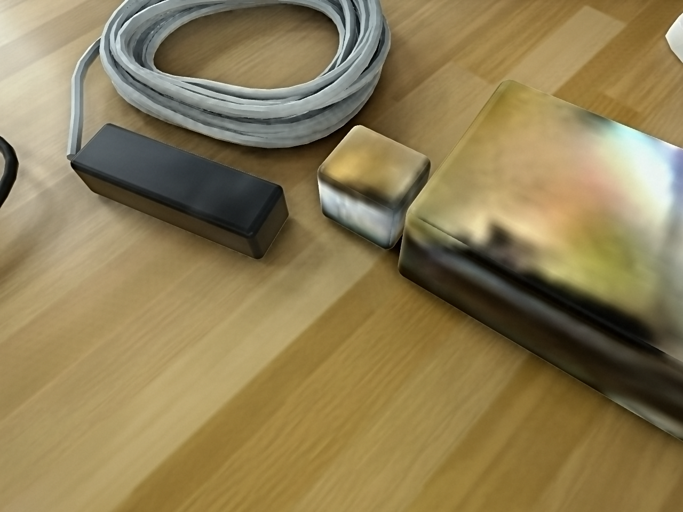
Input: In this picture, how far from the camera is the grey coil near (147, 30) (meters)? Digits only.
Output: 0.24
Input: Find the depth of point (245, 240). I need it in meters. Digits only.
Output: 0.17
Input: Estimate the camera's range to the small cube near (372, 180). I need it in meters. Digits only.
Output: 0.17
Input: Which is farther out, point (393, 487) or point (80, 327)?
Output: point (80, 327)
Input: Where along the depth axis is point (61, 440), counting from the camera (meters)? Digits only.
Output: 0.16
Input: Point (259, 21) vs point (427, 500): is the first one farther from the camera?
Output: yes
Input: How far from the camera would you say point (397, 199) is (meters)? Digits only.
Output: 0.16
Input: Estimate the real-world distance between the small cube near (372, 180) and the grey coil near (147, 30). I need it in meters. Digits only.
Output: 0.16
